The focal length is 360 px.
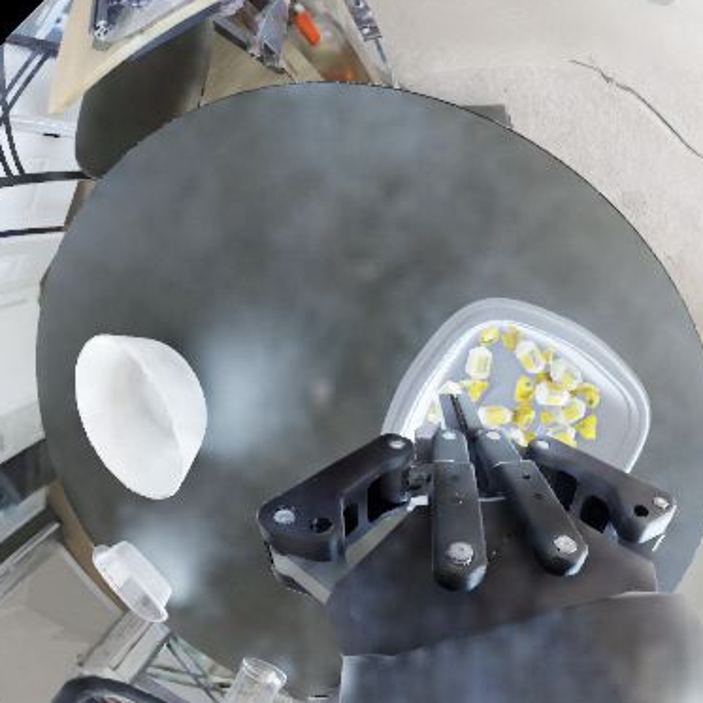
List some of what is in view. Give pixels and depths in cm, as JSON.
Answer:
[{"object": "sweet", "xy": [475, 391], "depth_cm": 25.2}, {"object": "dark grey furniture", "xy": [129, 117], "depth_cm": 61.2}, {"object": "bowl", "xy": [123, 417], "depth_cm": 34.5}, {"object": "empty plastic container", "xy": [146, 587], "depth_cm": 43.8}]

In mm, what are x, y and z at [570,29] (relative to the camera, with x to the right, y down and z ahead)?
(616, -1036, 640)

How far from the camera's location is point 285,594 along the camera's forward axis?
1.305 ft

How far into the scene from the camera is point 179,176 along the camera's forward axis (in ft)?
0.96

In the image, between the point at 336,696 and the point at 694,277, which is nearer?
the point at 336,696

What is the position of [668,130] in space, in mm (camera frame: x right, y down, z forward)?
(912, -711, 629)

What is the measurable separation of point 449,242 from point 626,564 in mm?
227

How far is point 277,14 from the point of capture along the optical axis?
260mm

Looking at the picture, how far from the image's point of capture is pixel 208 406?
1.128 feet

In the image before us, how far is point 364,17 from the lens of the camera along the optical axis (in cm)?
23.3

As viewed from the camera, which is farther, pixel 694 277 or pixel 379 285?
pixel 694 277

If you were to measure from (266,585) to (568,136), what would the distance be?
4.009 feet

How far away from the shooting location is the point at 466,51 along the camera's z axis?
0.77 meters

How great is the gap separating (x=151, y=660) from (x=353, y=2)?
5.575ft

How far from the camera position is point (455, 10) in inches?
28.91

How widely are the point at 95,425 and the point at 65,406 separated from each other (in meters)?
0.23

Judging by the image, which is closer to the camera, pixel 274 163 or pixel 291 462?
pixel 274 163

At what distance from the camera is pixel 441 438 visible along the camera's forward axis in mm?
117
